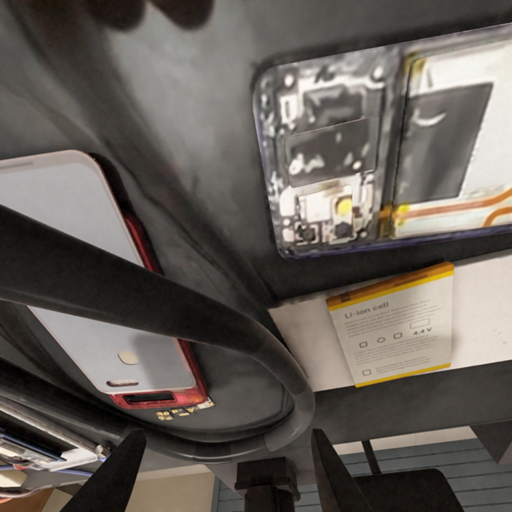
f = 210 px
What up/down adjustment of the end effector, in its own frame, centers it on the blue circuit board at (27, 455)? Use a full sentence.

The vertical component of the blue circuit board at (27, 455)'s offset from the gripper axis, in the wrist image, is 14.4 cm down.

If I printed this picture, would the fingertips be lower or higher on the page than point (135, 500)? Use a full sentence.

The fingertips are higher in the picture.

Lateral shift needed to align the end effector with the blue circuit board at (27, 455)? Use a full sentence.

The left-right offset of the blue circuit board at (27, 455) with respect to the end effector is 20.7 cm to the left.

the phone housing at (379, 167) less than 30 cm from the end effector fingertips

yes

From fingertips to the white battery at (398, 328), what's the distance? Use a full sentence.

Right now, the white battery at (398, 328) is 10.8 cm from the gripper tips.

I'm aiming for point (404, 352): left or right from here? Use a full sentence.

With the gripper as reference, point (404, 352) sits to the right.

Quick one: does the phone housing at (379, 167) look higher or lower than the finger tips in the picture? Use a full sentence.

The phone housing at (379, 167) is higher in the picture.

